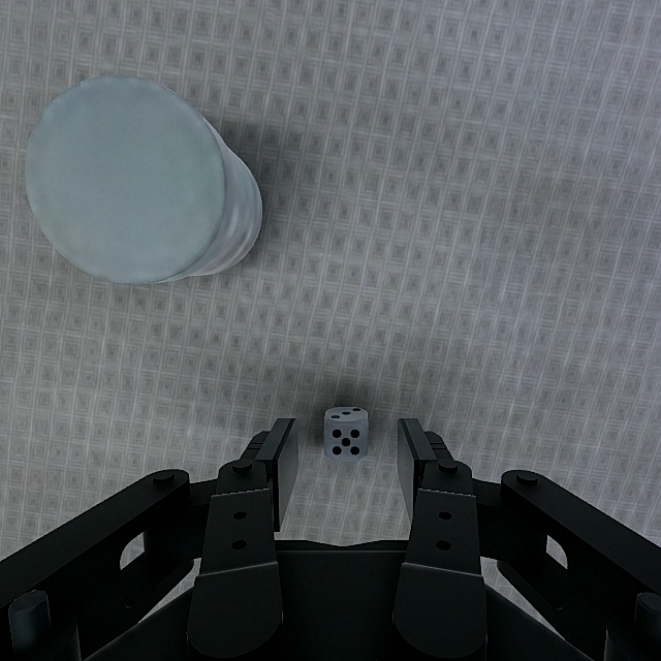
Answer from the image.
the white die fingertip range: 10 mm
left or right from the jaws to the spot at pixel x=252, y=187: left
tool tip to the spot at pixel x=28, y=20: 190 mm
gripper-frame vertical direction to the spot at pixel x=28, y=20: up
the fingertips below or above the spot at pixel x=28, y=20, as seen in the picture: below
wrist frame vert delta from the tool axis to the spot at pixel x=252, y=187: 92 mm up
